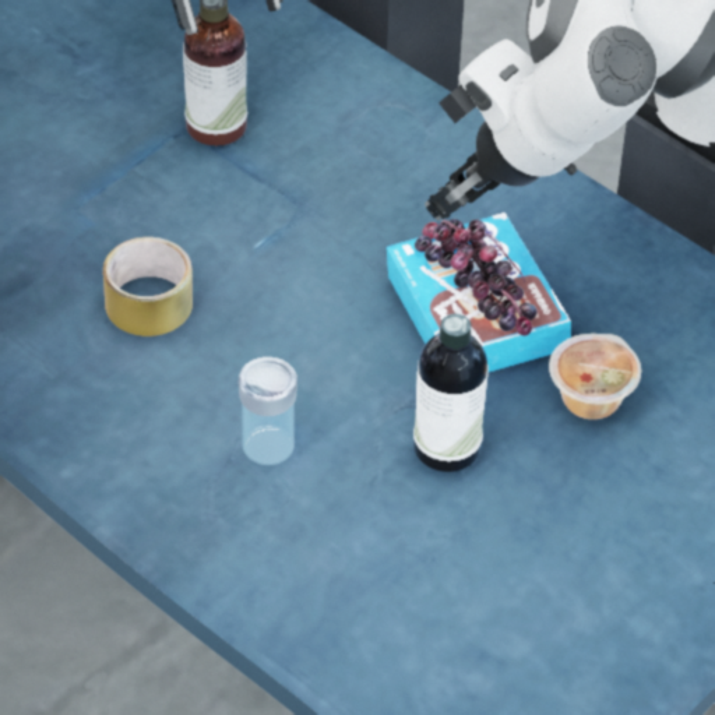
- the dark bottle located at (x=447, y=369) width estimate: 0.07 metres
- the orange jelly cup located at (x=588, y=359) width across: 0.09 metres
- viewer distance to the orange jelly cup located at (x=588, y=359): 2.78 metres
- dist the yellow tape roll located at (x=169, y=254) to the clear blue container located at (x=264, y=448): 0.27 metres
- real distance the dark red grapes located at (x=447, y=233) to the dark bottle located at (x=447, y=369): 0.26 metres
